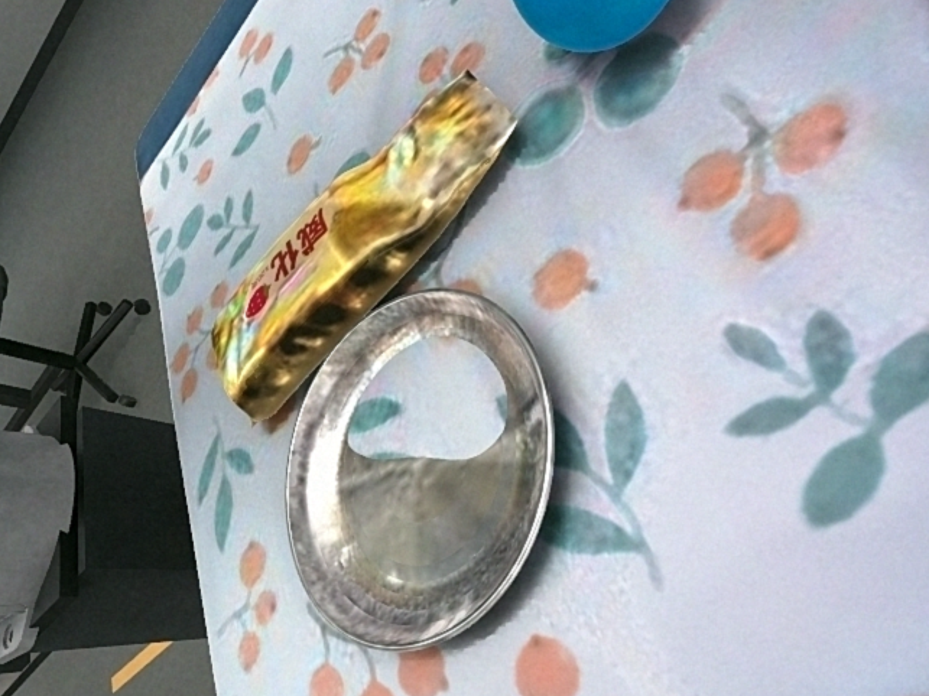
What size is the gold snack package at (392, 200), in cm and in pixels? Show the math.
Actual size ~ 17.9 cm
Edges: (222, 383), (493, 94)
Apparent size = sqrt((493 - 222)**2 + (383 - 94)**2) = 396 px
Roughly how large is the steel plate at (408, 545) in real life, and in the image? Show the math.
Actual size ~ 13.7 cm
Edges: (383, 650), (455, 288)
Apparent size = sqrt((455 - 383)**2 + (650 - 288)**2) = 369 px
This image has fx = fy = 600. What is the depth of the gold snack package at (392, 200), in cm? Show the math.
Depth = focal length * actual size / apparent size = 600 * 17.9 / 396 = 27.1 cm
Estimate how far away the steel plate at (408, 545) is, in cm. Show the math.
Depth = focal length * actual size / apparent size = 600 * 13.7 / 369 = 22.3 cm
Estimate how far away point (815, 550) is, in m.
0.152
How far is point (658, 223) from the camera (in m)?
0.201
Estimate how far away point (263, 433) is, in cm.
31.1
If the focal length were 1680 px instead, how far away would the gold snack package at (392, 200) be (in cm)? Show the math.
Depth = focal length * actual size / apparent size = 1680 * 17.9 / 396 = 75.9 cm
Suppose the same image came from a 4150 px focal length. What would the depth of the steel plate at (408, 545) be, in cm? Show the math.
Depth = focal length * actual size / apparent size = 4150 * 13.7 / 369 = 154.1 cm
